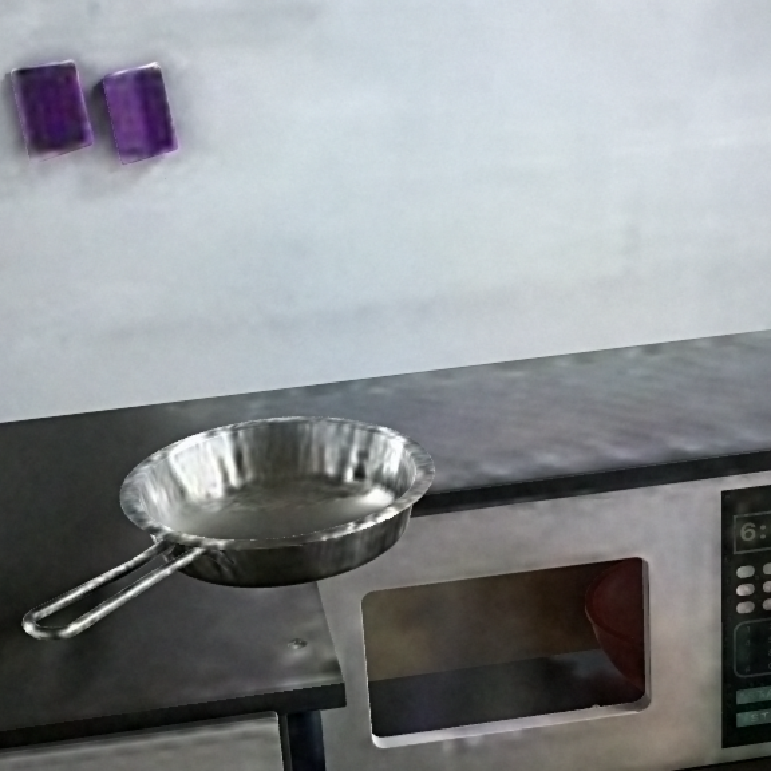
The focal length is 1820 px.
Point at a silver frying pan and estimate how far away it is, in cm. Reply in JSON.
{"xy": [352, 485], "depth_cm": 78.6}
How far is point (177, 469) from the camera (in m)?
0.772
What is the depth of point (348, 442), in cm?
78.7
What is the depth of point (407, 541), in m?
0.789
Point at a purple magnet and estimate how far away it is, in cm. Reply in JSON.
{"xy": [54, 110], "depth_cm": 104.4}
